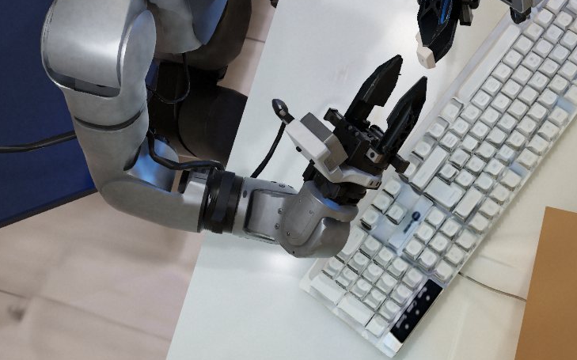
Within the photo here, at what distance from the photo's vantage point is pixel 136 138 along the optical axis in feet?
2.84

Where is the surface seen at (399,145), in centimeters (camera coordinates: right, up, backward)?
(10.2, 3.1, -87.8)

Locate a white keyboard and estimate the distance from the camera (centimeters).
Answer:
(453,203), 99.0 centimeters

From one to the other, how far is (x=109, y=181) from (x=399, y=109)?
284 millimetres

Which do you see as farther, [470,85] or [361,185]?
[470,85]

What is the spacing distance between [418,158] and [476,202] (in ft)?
0.26

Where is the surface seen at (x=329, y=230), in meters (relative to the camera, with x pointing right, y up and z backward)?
(0.039, -0.048, -0.902)

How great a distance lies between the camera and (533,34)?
101.2 centimetres

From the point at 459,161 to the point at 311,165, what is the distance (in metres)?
0.17

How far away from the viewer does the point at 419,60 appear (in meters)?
0.88

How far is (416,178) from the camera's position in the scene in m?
1.00

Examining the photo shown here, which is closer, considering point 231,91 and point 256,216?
point 256,216

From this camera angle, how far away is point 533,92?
1.00 metres

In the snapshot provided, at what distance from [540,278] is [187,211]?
339mm

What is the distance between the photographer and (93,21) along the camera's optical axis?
2.518ft

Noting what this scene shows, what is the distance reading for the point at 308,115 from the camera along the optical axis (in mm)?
845

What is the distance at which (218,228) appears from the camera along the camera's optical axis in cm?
94.4
